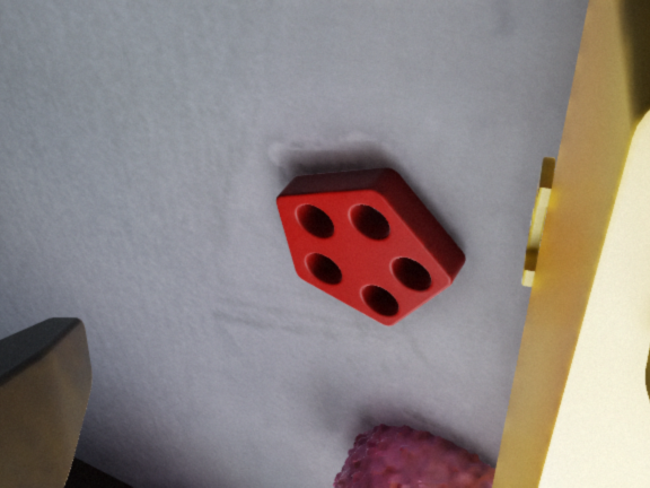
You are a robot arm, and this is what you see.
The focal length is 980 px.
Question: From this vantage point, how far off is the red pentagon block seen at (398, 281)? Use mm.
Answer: Roughly 275 mm

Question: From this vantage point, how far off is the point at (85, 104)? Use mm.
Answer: Roughly 313 mm

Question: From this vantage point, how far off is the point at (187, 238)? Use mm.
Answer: Roughly 336 mm

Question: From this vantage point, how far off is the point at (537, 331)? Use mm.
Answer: Roughly 168 mm

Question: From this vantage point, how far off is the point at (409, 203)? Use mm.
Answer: Roughly 259 mm

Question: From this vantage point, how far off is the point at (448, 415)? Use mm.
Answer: Roughly 327 mm

